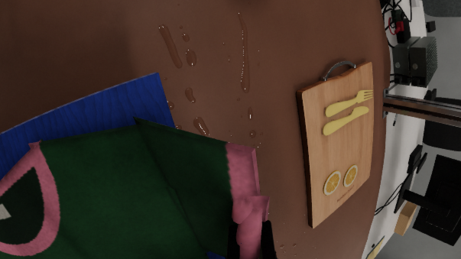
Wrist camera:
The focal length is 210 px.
the yellow knife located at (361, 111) along-axis offset from the fingertips	308 mm.
the wooden cutting board located at (324, 160) left or right of hand	Right.
range to the wooden cutting board located at (324, 160)	376 mm.
the yellow fork offset from fingertips along pointing direction	248 mm.
TCP lateral offset to the yellow knife	Right: 256 mm.
the yellow fork left-right relation to gripper	Right.
